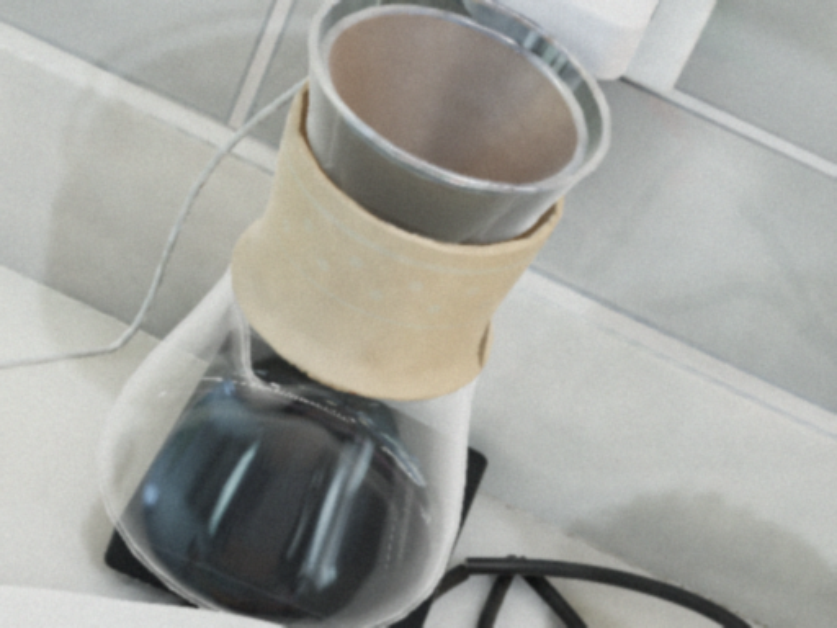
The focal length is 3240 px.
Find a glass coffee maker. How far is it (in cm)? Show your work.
Position in the image: (380, 491)
Edge pixels: (119, 394), (454, 541)
Size in the image = √((454 - 119)² + (541 - 394)²) = 366 px
Physical size ≈ 13.5 cm
Depth = focal length · physical size / size in the image = 3240 · 13.5 / 366 = 119.5 cm
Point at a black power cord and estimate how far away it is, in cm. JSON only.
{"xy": [563, 607], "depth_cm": 128.1}
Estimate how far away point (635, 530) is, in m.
1.315
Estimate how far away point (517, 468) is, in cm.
131.4
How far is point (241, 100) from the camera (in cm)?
126.5
